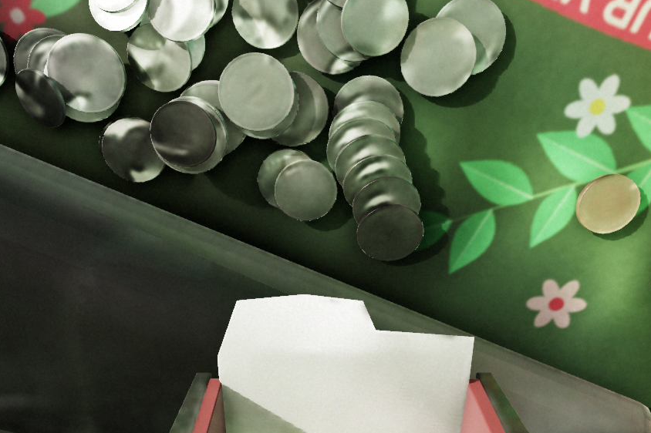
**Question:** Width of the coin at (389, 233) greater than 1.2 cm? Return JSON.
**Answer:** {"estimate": true}

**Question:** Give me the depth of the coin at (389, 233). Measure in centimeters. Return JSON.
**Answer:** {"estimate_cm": 18.4}

